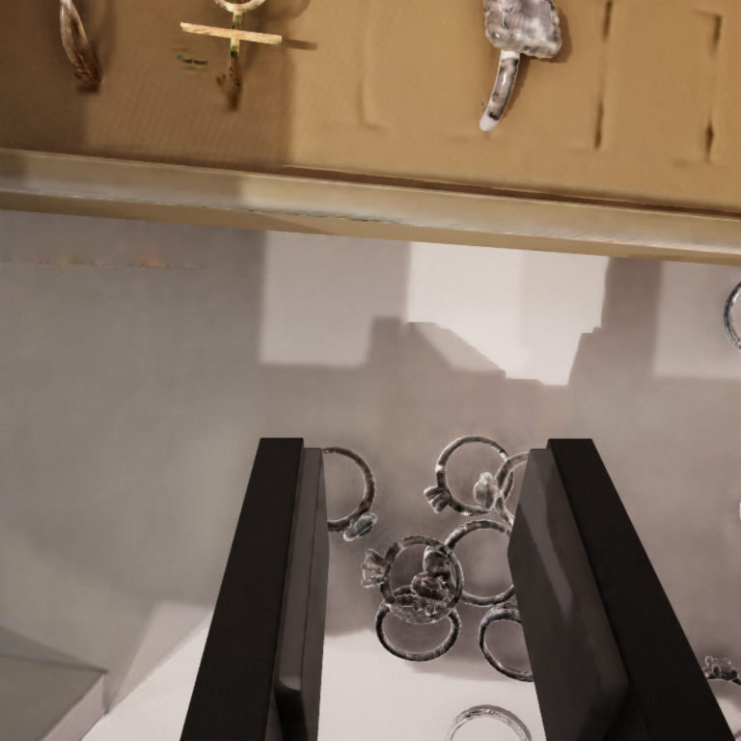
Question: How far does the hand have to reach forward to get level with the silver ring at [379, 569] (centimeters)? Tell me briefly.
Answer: 1.6 cm forward.

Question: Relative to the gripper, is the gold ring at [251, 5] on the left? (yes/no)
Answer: yes

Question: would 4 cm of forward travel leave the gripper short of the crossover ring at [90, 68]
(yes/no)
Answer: no

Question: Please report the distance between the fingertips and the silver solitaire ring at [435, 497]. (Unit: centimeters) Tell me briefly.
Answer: About 4.5 cm.

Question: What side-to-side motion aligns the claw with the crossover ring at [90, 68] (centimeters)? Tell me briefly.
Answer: About 4.8 cm left.

